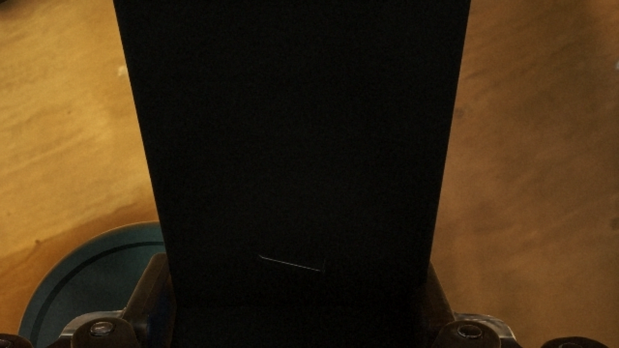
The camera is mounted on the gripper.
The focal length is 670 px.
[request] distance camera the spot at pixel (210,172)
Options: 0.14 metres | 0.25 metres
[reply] 0.14 metres
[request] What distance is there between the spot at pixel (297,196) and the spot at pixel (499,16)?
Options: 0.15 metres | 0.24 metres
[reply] 0.15 metres
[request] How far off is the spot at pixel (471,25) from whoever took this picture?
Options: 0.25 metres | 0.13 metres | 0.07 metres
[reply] 0.25 metres
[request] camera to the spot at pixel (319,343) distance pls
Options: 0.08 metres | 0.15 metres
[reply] 0.15 metres
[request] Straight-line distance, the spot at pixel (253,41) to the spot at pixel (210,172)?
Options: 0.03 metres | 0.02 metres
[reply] 0.03 metres
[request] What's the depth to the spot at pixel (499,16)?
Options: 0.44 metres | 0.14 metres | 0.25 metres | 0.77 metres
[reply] 0.25 metres
